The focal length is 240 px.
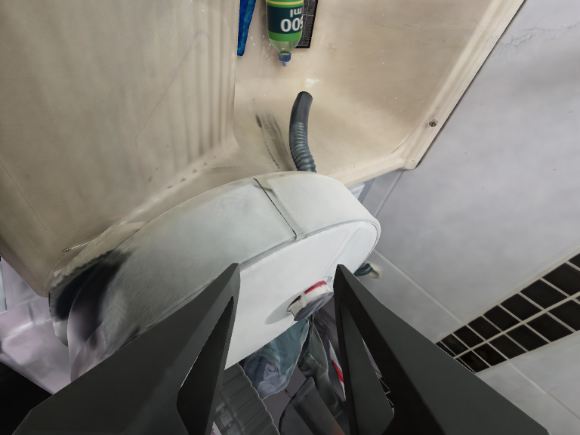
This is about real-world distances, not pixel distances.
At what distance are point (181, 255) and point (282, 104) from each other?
1.339ft

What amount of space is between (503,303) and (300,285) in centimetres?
47.5

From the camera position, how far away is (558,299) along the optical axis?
0.415m

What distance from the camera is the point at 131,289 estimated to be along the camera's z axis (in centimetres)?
15.3

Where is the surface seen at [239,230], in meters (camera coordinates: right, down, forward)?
(-0.034, 0.009, 0.161)

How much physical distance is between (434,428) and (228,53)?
0.306m

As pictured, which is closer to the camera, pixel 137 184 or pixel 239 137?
pixel 137 184

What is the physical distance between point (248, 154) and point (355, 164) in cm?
17.3

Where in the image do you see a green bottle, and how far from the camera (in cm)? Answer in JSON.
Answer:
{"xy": [282, 39], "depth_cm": 40.2}

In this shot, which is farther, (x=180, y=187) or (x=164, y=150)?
(x=180, y=187)

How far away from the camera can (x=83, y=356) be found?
0.519 ft

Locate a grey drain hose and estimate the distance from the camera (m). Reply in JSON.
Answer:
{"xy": [297, 150], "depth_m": 0.290}

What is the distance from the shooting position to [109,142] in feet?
0.553

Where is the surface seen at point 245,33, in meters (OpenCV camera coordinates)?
(-0.072, -0.293, 0.384)

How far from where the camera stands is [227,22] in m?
0.230

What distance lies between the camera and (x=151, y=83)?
181mm

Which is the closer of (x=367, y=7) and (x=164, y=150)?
(x=164, y=150)

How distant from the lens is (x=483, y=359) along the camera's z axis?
0.544 m

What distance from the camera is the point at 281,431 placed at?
0.466m
